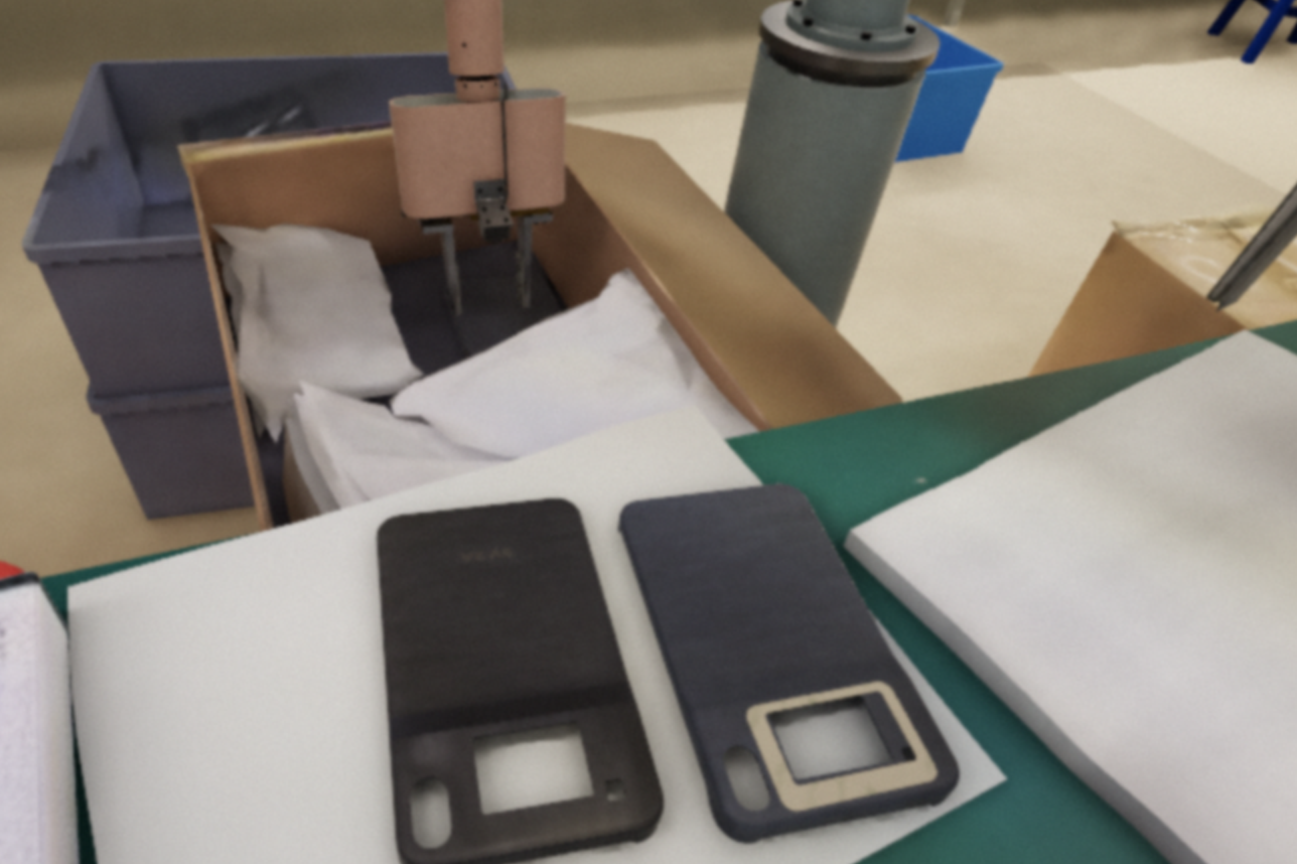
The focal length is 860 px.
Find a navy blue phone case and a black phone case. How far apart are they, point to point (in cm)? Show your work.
Navy blue phone case: at (797, 624), depth ≈ 47.1 cm
Black phone case: at (521, 630), depth ≈ 45.8 cm
Gap across the image ≈ 15.0 cm
Depth gap = 47.1 - 45.8 = 1.3 cm
Distance = sqrt(gap across the image^2 + depth gap^2) = sqrt(15.0^2 + 1.3^2) = 15.1 cm
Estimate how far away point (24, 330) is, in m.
1.758
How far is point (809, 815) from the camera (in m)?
0.391
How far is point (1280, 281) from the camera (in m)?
1.290
